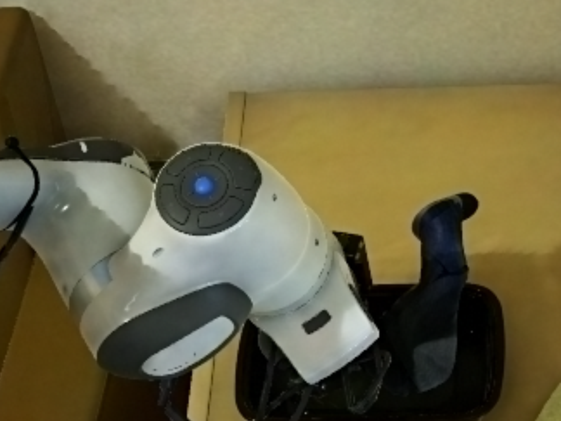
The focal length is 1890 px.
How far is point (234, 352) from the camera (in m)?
1.651
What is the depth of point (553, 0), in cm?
178.6
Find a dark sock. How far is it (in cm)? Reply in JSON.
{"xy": [409, 343], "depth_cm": 152.8}
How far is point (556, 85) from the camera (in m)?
1.854
